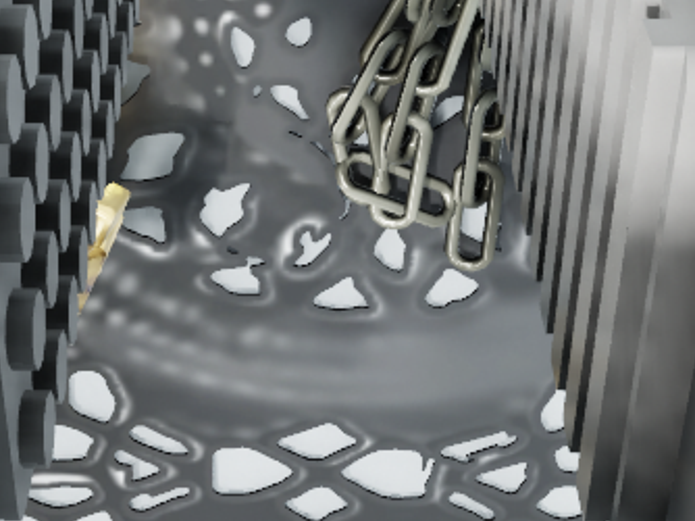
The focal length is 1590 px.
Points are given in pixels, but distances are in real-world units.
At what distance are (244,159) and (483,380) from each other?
0.047 m

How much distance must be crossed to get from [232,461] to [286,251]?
36 millimetres

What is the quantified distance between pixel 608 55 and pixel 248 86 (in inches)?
4.87

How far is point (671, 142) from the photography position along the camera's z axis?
0.055m

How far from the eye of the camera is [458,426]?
21.6 centimetres

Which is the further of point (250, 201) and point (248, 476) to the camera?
point (248, 476)

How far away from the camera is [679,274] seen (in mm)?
57

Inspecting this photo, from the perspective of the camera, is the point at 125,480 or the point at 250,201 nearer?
the point at 250,201

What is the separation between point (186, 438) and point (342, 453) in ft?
0.070

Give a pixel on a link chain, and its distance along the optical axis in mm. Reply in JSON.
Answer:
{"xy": [413, 46], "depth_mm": 179}

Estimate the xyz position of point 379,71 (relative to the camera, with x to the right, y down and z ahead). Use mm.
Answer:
(4, -22, 182)

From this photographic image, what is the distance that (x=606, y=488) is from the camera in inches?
2.54

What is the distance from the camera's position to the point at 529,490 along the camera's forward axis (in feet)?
0.735

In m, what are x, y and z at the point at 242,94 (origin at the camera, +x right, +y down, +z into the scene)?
(-0.012, -0.019, 0.184)

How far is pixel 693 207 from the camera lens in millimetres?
56

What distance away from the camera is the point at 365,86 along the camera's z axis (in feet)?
0.593

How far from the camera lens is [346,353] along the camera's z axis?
8.16 inches
